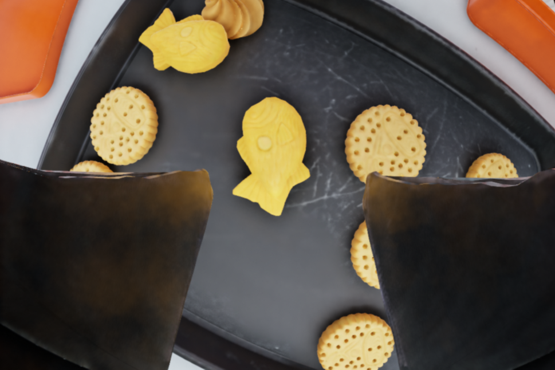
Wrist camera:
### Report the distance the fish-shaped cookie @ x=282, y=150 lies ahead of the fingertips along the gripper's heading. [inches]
I'd say 1.8 in.

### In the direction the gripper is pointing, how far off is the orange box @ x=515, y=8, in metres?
Roughly 0.101 m.

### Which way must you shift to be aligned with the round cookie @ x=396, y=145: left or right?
Should be right.

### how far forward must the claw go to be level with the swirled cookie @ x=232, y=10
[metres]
The swirled cookie @ x=232, y=10 is 0.109 m ahead.

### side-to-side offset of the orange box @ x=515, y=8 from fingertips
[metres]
From here, 0.156 m to the right.

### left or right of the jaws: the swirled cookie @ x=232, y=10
Left, that's it.

